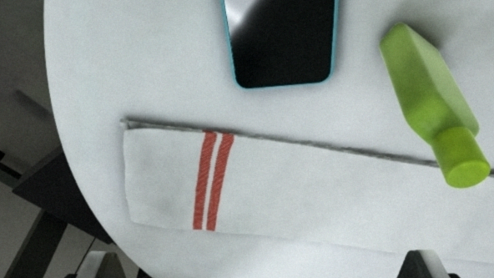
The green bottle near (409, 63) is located 0.147 m from the end effector's fingertips.
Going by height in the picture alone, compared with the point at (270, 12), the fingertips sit lower.
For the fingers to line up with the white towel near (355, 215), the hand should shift 0.103 m to the right.
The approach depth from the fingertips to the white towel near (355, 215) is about 0.195 m.
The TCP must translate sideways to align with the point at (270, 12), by 0.007 m to the right.
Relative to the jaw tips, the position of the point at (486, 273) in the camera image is lower.
